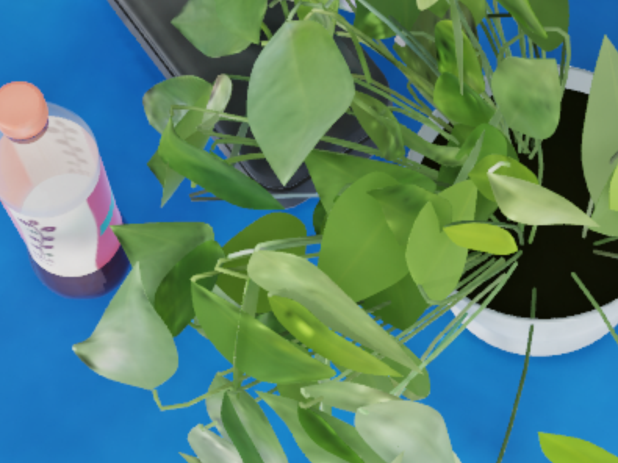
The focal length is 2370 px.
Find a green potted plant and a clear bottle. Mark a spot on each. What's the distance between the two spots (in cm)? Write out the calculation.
Green potted plant: pixel (576, 194), depth ≈ 142.7 cm
Clear bottle: pixel (50, 215), depth ≈ 137.5 cm
Offset in the image plane ≈ 30.9 cm
Depth offset = 142.7 − 137.5 = 5.2 cm
Distance = √(offset in the image plane² + depth offset²) = √(30.9² + 5.2²) = 31.3 cm
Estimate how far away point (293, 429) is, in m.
1.292
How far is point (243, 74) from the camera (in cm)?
148.4
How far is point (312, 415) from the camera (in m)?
1.274
